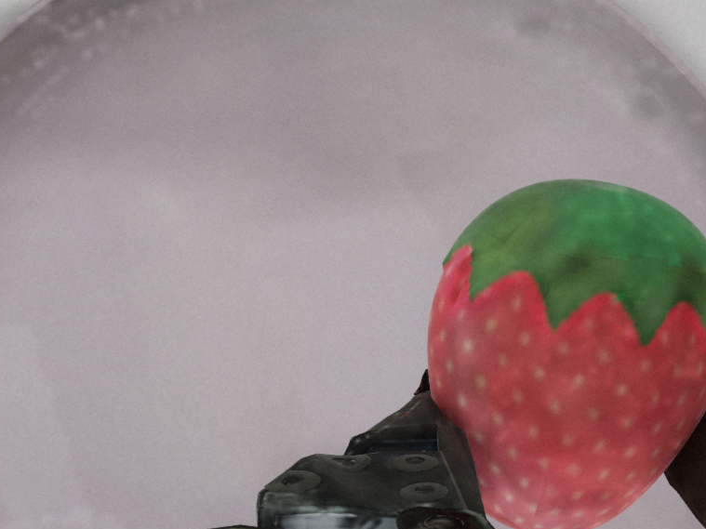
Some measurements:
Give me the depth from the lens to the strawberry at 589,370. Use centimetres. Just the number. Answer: 15.8
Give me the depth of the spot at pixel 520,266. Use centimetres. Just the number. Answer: 16.1
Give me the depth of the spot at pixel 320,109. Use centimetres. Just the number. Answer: 29.5
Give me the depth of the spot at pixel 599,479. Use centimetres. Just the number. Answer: 16.7
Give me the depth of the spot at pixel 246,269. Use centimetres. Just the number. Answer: 30.2
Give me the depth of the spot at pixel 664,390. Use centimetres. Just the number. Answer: 16.1
